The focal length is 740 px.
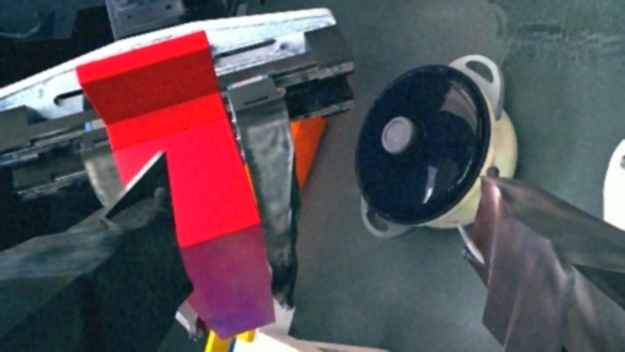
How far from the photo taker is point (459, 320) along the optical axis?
54.7 cm

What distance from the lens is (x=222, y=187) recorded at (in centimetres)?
16.2

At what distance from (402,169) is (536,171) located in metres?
0.097

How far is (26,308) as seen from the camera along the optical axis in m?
0.067

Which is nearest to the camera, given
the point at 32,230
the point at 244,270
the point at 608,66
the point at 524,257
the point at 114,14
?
the point at 524,257

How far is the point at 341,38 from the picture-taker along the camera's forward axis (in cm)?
31.8

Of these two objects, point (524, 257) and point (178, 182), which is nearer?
point (524, 257)

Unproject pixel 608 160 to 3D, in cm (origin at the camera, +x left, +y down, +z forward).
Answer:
(-19.7, -1.0, 49.6)

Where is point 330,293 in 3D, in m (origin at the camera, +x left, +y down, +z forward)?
(-0.015, 0.102, 0.644)

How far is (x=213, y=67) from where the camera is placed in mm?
154

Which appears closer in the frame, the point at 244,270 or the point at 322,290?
the point at 244,270

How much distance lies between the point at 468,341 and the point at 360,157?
15.6cm

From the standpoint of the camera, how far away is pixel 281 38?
320 millimetres

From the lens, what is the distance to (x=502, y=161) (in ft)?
1.696

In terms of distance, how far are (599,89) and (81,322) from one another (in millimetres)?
495

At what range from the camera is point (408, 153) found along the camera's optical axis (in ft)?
1.715

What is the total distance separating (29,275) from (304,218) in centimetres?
61.4
